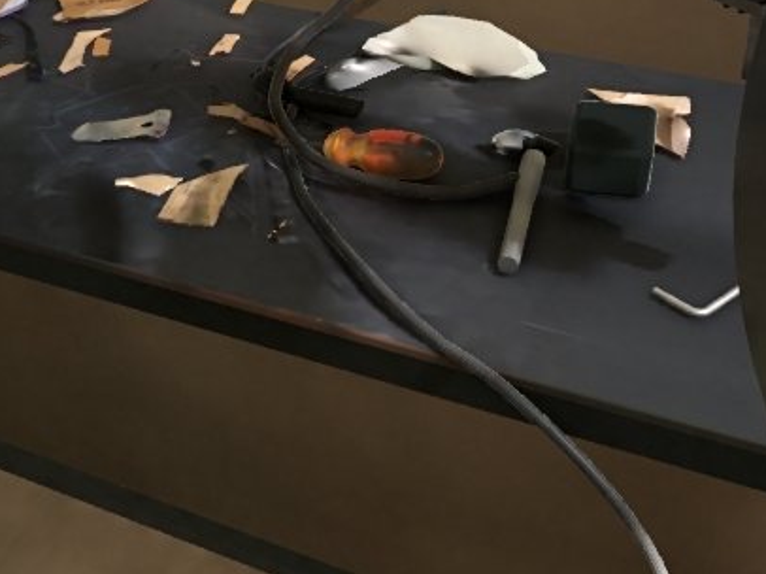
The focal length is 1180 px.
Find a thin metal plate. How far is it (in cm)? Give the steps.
Location: (129, 125)
Endpoints: (75, 128), (169, 121)
Apparent size = √((169 - 75)² + (128 - 121)²) = 94 px
True size ≈ 6.4 cm
Distance = focal length × true size / apparent size = 1180 × 6.4 / 94 = 80.3 cm
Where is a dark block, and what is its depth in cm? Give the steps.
Location: (610, 131)
Endpoints: (568, 144), (654, 153)
Apparent size = √((654 - 568)² + (153 - 144)²) = 86 px
True size ≈ 4.8 cm
Distance = focal length × true size / apparent size = 1180 × 4.8 / 86 = 65.9 cm
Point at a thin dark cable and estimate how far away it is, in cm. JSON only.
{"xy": [446, 350], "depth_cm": 59.4}
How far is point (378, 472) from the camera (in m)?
1.341
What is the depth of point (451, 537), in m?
1.347
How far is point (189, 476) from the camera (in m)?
1.531
